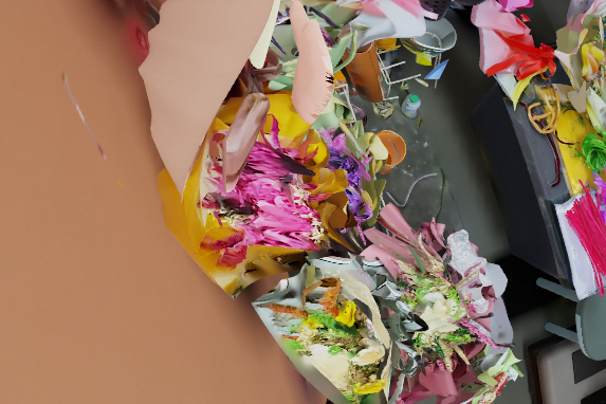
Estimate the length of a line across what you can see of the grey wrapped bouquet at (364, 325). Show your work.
Physical size ≈ 23.8 cm
Edges: (304, 378), (403, 291)
Apparent size = √((403 - 304)² + (378 - 291)²) = 132 px
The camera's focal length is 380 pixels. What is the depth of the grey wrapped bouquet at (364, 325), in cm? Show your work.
Distance from the camera = focal length × physical size / apparent size = 380 × 23.8 / 132 = 68.5 cm
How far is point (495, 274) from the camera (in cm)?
120.4
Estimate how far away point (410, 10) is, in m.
0.867
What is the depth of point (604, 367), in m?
1.245
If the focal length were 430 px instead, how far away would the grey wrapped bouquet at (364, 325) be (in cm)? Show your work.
Distance from the camera = focal length × physical size / apparent size = 430 × 23.8 / 132 = 77.5 cm
